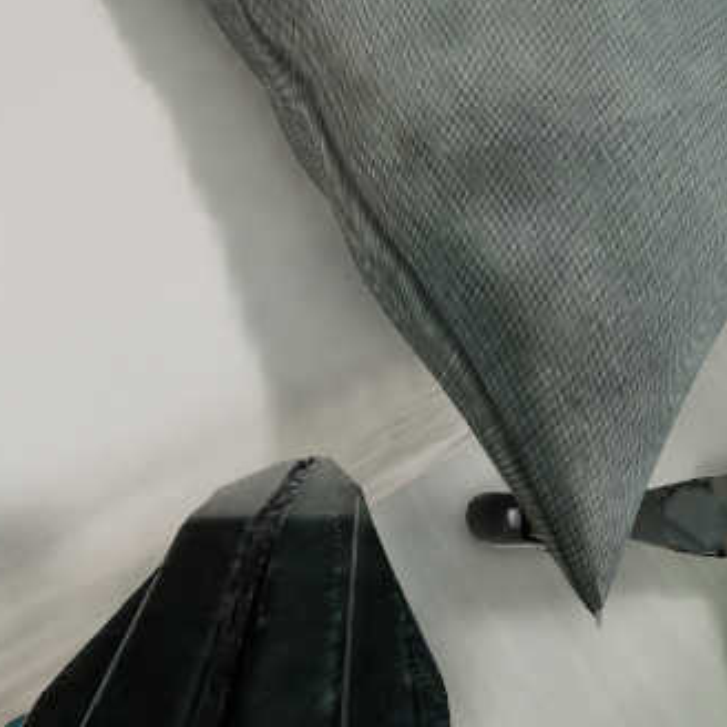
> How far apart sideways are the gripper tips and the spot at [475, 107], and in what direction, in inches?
From here, 1.0 inches right.
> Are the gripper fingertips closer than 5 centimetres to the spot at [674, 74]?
no
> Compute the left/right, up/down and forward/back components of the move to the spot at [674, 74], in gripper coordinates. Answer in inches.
The gripper should go 2.1 inches right, 2.3 inches up and 0.4 inches forward.
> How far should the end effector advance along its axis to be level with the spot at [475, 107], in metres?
0.011 metres from the fingertips.
